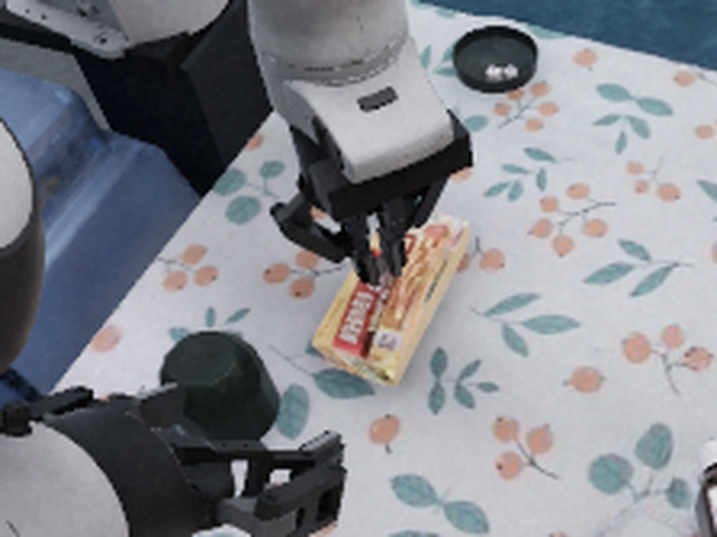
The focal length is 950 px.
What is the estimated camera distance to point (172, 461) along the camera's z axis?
386 millimetres

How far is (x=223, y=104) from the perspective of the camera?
1.061 m

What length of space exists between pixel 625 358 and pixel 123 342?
0.392 metres

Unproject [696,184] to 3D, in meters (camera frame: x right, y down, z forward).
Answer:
(0.292, -0.074, 0.796)

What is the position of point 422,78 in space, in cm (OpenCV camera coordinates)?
(3.7, -10.4, 53.6)

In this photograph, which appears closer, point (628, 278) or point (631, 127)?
point (628, 278)

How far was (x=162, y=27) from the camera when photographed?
3.233 ft

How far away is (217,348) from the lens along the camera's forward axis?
679mm

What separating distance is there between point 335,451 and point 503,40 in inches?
23.25

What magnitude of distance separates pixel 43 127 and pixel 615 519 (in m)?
0.620

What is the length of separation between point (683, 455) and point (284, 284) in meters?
0.347

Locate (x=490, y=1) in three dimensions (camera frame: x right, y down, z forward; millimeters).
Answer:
(138, -275, 994)

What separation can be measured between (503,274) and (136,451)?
445 millimetres

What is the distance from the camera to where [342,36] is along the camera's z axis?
517 millimetres

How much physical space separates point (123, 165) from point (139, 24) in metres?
0.136

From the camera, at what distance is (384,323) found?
726 mm

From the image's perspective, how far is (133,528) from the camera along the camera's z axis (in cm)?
35.7

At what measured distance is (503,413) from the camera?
686mm

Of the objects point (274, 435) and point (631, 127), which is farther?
point (631, 127)

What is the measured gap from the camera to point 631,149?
83.3cm
